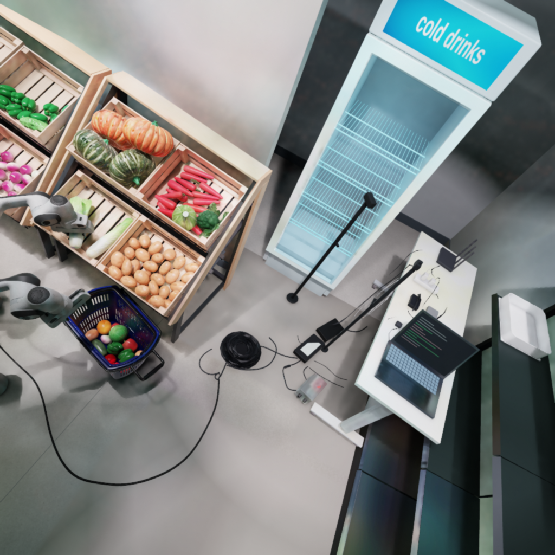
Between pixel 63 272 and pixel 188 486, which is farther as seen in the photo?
pixel 63 272

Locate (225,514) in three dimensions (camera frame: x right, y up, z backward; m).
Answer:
(-0.274, -1.240, -1.818)

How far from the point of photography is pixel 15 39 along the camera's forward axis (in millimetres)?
1853

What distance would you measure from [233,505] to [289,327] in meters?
1.158

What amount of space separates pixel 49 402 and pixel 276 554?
1431mm

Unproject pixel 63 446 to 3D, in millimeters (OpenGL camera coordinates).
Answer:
(-1086, -858, -1765)

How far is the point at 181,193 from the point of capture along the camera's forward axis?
1.806 meters

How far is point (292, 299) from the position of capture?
106.88 inches

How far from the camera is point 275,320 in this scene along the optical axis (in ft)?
8.459

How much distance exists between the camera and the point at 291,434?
2.153m

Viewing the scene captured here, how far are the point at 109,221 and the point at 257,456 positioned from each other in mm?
1612

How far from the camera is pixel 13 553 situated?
150.4 cm

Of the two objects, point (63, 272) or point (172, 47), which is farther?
point (63, 272)

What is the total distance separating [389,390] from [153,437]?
4.232 feet

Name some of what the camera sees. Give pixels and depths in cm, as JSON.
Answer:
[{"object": "laptop", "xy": [421, 356], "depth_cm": 183.3}, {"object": "orange pumpkin", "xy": [157, 140], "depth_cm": 165.5}, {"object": "green pumpkin", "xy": [93, 144], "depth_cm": 168.1}, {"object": "blue basket", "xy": [141, 314], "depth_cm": 190.9}]

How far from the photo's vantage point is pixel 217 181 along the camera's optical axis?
6.260 feet

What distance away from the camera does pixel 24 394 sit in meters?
1.834

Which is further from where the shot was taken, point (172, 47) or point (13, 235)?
point (13, 235)
